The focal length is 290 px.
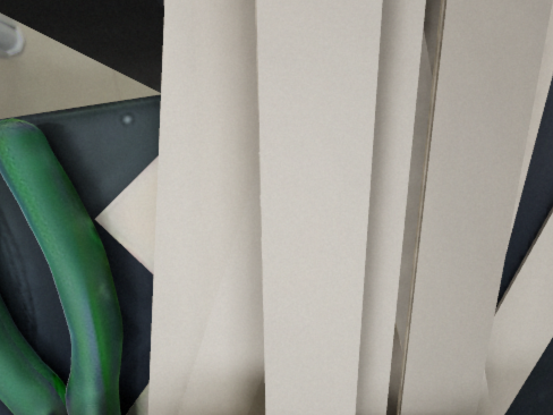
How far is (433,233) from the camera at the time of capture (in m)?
0.084

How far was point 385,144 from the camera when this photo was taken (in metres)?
0.080

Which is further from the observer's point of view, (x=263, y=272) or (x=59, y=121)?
(x=59, y=121)

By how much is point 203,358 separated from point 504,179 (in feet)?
0.384

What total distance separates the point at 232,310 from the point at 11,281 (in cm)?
8.7

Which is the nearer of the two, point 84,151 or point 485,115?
point 485,115

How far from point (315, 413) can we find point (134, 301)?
7.9cm

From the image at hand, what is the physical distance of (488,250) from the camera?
0.083m

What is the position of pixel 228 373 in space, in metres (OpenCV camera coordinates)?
(-0.018, 0.065, 0.109)

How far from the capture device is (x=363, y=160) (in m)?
0.068

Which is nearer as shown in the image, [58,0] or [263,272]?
[263,272]

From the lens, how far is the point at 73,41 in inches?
13.18

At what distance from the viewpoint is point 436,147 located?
3.14 inches

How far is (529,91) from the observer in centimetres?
7.6

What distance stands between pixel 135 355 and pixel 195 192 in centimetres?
7.6

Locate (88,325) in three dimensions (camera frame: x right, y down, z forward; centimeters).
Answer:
(-6.4, 4.1, 10.1)

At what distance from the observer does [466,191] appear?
3.19 inches
